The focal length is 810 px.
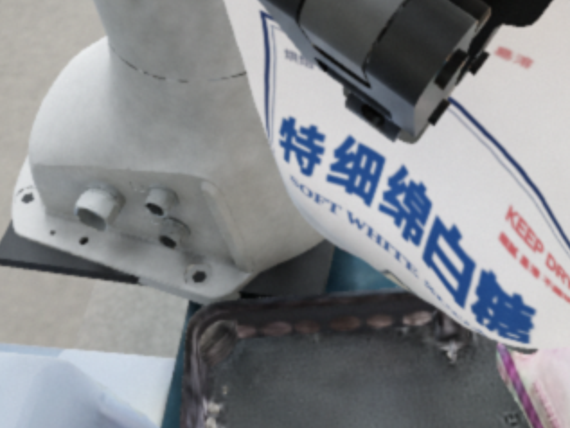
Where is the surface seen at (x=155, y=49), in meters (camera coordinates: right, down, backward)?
(-0.058, -0.074, -0.360)

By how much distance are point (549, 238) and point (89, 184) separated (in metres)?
0.319

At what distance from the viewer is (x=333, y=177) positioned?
0.796ft

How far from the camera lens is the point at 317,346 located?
0.440m

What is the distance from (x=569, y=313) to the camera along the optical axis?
206 millimetres

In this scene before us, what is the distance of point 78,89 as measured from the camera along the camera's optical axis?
44.7 cm

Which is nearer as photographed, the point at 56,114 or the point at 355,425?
the point at 355,425

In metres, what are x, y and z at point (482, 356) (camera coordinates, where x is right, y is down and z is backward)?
(0.104, 0.075, -0.425)

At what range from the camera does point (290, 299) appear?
42.3 centimetres

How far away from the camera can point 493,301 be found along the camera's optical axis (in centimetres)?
21.3

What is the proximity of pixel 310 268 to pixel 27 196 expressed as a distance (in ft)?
0.630

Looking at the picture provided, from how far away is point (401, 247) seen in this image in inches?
9.23

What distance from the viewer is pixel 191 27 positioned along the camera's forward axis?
34.5 centimetres

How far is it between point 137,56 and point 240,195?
0.296 ft

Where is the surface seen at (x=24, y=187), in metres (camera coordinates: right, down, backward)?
(-0.167, -0.017, -0.521)

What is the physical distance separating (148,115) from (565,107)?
0.878 ft

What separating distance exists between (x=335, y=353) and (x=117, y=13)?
0.685 feet

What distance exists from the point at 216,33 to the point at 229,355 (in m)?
0.181

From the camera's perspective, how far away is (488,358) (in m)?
0.424
